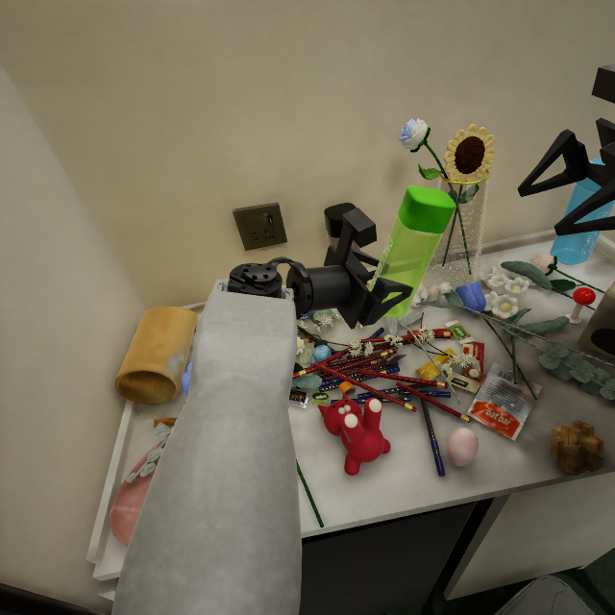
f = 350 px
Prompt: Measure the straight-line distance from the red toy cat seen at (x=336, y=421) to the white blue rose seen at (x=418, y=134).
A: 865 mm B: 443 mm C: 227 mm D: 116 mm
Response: B

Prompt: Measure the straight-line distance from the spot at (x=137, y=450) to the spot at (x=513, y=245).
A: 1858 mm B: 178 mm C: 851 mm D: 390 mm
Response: C

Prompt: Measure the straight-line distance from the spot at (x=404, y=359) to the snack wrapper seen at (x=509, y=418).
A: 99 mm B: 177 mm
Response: B

